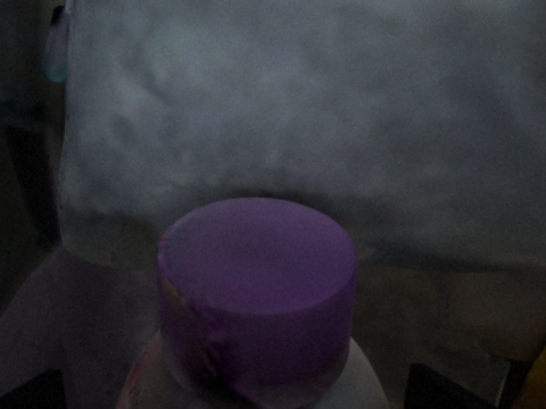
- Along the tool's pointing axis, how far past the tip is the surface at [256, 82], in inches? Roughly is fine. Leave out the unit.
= 1
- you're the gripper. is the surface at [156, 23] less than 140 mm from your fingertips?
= Yep.
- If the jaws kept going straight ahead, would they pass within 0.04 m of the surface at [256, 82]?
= Nope.
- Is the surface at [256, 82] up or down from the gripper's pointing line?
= up
